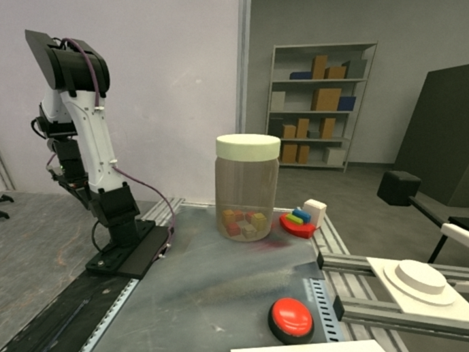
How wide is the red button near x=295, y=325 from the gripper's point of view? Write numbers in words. Seventy-three millimetres
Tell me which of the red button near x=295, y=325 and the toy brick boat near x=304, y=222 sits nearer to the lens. The red button
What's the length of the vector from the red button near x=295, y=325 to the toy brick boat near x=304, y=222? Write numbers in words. Three hundred eight millimetres
